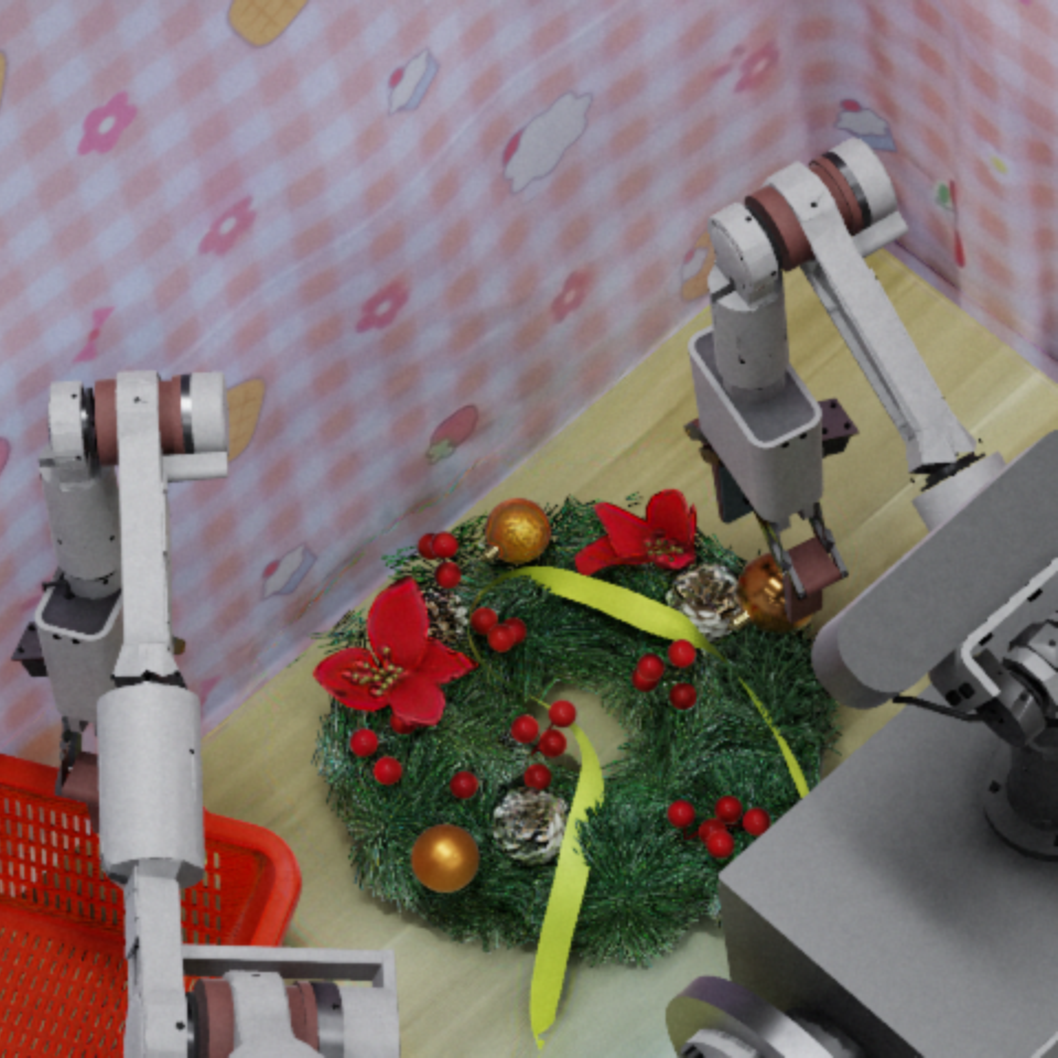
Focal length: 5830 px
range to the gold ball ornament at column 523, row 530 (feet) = 11.1
